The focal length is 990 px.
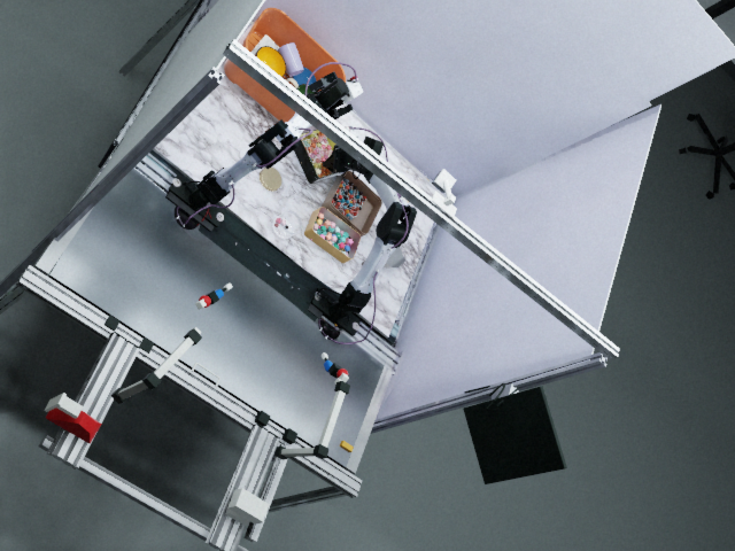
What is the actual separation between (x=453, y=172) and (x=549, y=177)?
0.45m

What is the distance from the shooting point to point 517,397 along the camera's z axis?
2.75 m

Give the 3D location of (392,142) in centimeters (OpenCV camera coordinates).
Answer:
(9.5, -51.2, 380.5)

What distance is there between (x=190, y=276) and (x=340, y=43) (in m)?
1.05

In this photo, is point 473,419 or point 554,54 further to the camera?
point 554,54

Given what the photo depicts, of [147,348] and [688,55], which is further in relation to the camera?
[688,55]

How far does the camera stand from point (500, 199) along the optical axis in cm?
367.8

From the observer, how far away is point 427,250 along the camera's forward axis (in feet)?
12.50

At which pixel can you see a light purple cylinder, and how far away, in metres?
[291, 68], 3.429 metres

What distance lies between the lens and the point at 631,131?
3.34m

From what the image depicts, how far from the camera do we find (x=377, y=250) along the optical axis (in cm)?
319.0

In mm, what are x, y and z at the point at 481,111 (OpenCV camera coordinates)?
(411, -589, 3546)

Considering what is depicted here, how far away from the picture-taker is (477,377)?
303.8 centimetres

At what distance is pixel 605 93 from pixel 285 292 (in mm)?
1260

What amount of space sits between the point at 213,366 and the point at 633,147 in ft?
5.06

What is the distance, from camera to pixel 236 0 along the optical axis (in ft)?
9.74

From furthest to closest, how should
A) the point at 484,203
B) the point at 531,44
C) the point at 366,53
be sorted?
the point at 484,203
the point at 366,53
the point at 531,44

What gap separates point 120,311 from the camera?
2850 mm
